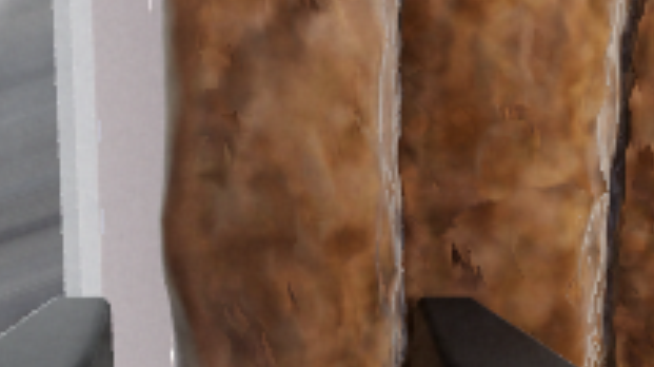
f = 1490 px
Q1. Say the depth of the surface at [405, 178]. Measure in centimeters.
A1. Maybe 10.9 centimeters.

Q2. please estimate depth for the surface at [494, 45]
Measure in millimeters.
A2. The camera is 107 millimeters from the surface at [494, 45].

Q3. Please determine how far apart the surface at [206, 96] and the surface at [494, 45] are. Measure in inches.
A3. Looks like 1.1 inches.

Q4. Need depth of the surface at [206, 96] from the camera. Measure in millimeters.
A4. Roughly 87 millimeters.

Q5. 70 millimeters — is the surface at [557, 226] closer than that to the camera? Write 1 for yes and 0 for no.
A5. 0

